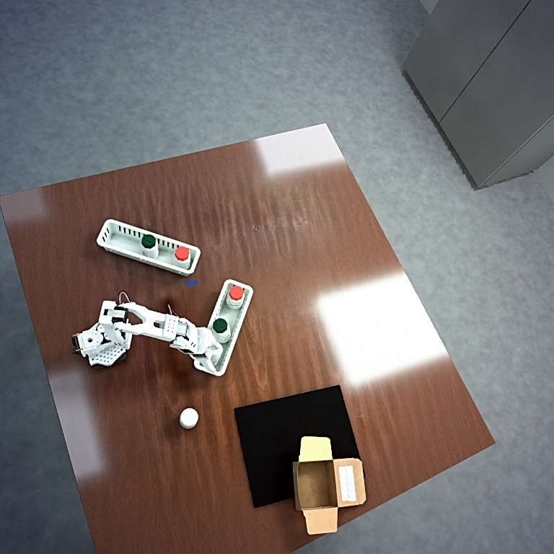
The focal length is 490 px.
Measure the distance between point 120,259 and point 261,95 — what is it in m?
1.690

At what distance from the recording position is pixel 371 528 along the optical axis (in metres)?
1.970

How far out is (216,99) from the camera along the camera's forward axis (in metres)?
2.643

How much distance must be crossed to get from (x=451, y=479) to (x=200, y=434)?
1.369 m

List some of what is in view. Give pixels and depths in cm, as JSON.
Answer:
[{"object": "green capped pill bottle", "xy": [151, 247], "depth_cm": 131.0}, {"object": "cardboard box", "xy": [311, 482], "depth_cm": 123.1}, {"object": "black mat", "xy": [265, 422], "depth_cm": 126.5}]

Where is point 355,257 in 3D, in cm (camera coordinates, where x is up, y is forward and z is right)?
(6.1, 151.5, 24.0)

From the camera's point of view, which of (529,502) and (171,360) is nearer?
(171,360)

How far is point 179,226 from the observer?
4.707 ft

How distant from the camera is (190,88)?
263.8cm

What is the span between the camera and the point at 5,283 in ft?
6.725

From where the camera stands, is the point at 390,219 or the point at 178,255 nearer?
the point at 178,255

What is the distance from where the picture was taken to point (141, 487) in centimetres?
115.6

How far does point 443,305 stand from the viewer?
7.990 feet

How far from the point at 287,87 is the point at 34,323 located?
6.705ft

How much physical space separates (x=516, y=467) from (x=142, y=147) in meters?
2.284

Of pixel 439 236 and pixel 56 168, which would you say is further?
pixel 439 236

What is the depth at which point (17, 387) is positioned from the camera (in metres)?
1.908

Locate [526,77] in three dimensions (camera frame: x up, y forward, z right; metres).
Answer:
(0.908, 2.253, 1.138)
